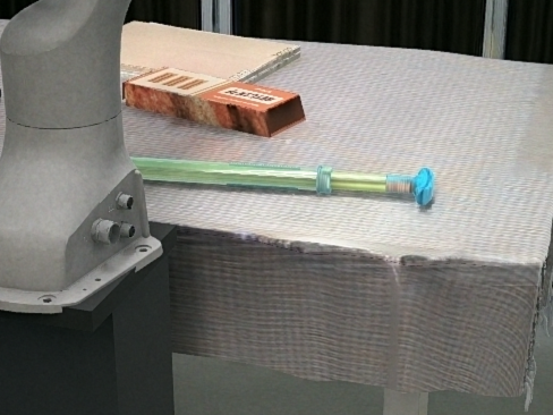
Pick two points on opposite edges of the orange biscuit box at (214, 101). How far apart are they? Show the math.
Real size ≈ 24.9 cm
Opposite edges: (122, 82), (304, 120)
Apparent size = √((304 − 122)² + (120 − 82)²) = 186 px
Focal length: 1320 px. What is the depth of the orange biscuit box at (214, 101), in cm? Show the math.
Depth = focal length × real size ÷ apparent size = 1320 × 24.9 ÷ 186 = 176.7 cm
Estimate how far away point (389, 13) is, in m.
2.536
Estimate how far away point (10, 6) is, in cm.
256.1
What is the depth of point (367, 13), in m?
2.532
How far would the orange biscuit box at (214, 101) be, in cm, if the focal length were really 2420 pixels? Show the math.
Depth = focal length × real size ÷ apparent size = 2420 × 24.9 ÷ 186 = 324.0 cm
